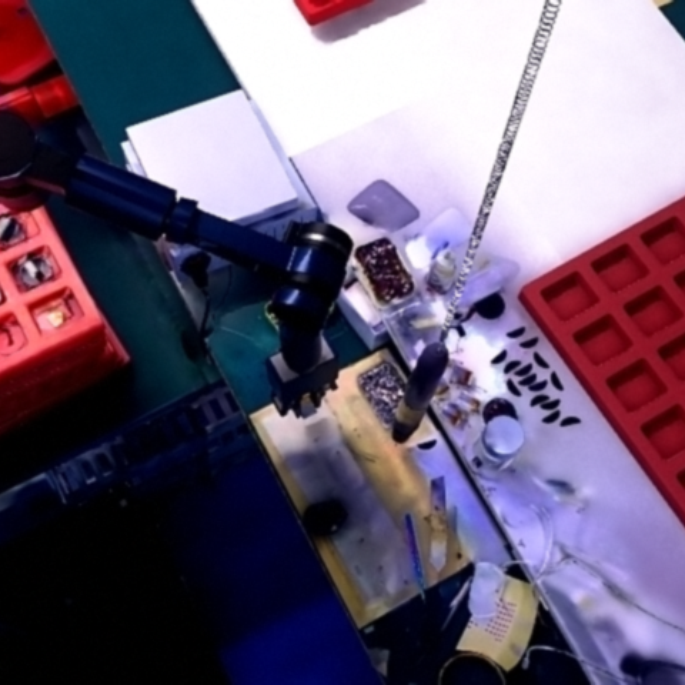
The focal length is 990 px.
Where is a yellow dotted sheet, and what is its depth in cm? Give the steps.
Location: (508, 634)
Endpoints: (487, 656), (523, 581)
Span in pixels = sqrt((523 - 487)^2 + (656 - 581)^2) = 83 px
True span ≈ 10.9 cm
Distance from the camera = focal length * true span / span in pixels = 990 * 10.9 / 83 = 130.0 cm
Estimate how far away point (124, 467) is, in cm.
187.2
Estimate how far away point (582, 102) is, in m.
1.500
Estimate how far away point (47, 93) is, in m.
1.786
